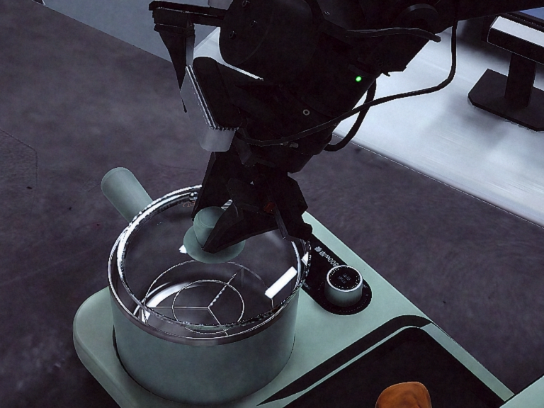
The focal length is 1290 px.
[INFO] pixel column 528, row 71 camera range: 4.5 ft
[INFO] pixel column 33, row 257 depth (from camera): 4.1 ft
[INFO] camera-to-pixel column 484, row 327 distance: 3.9 ft
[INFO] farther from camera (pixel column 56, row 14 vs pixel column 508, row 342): pixel column 56, row 14
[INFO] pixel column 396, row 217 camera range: 4.3 ft
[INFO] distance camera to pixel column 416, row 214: 4.3 ft
